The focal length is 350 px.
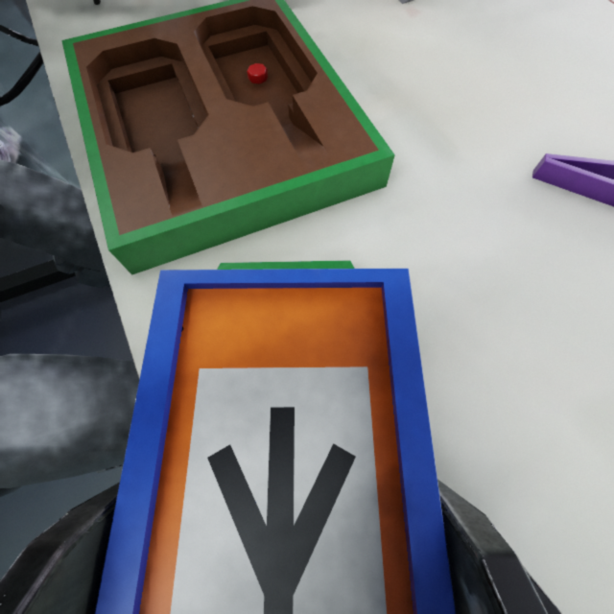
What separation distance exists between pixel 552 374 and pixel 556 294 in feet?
0.13

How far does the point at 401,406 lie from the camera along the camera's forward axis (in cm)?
8.3

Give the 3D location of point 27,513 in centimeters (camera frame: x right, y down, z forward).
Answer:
(-67.1, 49.6, 83.8)

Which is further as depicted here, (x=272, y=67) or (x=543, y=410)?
(x=272, y=67)

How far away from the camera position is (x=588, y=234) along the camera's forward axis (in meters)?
0.18

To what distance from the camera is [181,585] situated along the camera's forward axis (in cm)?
7.3

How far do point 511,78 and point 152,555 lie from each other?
304mm

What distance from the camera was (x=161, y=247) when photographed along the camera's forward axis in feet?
0.53

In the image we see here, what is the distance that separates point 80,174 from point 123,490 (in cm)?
19.0

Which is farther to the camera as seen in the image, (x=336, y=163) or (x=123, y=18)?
(x=123, y=18)

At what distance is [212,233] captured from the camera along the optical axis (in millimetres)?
168

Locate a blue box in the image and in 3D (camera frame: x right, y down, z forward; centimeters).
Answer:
(427, 563), at (2.4, 5.2, 7.0)

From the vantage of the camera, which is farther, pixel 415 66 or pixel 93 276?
pixel 93 276

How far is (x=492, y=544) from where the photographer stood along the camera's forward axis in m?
0.07

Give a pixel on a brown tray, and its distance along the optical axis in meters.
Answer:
(211, 129), 0.180 meters

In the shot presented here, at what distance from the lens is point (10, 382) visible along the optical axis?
0.797ft

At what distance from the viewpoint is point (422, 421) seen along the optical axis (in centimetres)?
8.1

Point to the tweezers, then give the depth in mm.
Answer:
(590, 180), 179 mm

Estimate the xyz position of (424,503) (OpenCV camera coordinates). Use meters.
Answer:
(0.025, 0.042, 0.075)

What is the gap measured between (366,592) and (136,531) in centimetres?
4.9
